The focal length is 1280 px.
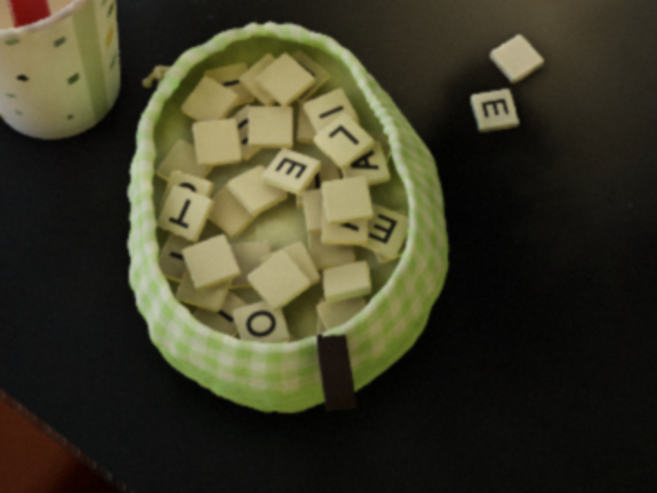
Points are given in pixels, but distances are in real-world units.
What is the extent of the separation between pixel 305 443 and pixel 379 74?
17.8cm

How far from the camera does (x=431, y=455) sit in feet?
1.723

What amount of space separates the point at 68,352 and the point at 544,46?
26.1 cm

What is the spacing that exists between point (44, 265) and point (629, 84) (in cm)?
28.0

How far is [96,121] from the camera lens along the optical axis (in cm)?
58.2

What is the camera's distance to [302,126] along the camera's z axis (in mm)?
546

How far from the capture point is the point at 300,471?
523mm

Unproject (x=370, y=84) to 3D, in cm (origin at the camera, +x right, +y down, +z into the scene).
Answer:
(1.7, -6.7, 52.7)

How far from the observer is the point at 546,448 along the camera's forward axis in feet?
1.726

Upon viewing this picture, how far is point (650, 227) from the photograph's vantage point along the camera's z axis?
565mm

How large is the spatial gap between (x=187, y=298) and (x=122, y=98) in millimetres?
125

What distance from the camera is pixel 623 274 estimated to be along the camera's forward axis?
1.825ft

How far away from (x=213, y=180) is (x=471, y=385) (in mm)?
139

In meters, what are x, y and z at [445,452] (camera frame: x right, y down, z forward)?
(0.048, 0.085, 0.526)

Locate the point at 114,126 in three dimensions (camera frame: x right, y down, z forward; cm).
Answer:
(-9.8, -5.5, 58.4)

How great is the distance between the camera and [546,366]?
1.771 ft

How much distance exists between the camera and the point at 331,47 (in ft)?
1.760

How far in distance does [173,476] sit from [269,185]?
125 mm
